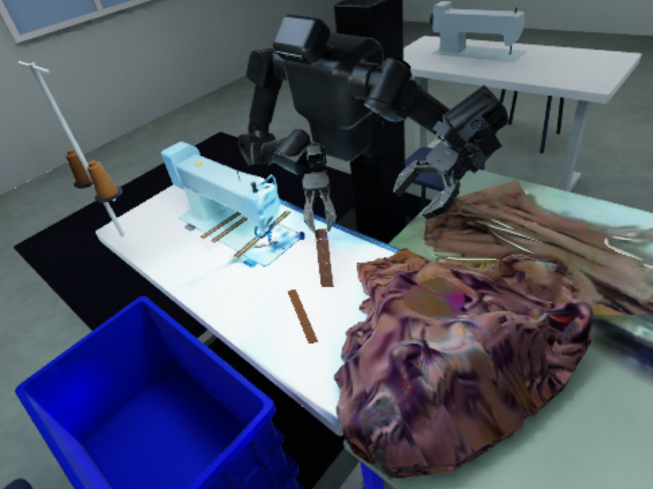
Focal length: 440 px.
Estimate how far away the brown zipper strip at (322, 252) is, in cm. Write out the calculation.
Actual span ≈ 17.2 cm
Endpoints: (320, 229), (327, 286)
Span in pixels = √((327 - 320)² + (286 - 229)²) = 57 px
Depth = focal length × actual span / span in pixels = 440 × 17.2 / 57 = 132.8 cm
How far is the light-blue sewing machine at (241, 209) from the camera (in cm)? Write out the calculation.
Actual span ≈ 53.8 cm
Endpoints: (164, 162), (296, 242)
Span in pixels = √((296 - 164)² + (242 - 162)²) = 154 px
Depth = focal length × actual span / span in pixels = 440 × 53.8 / 154 = 153.7 cm
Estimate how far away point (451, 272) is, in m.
1.073
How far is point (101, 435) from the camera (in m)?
1.432
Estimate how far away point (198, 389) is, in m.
1.510
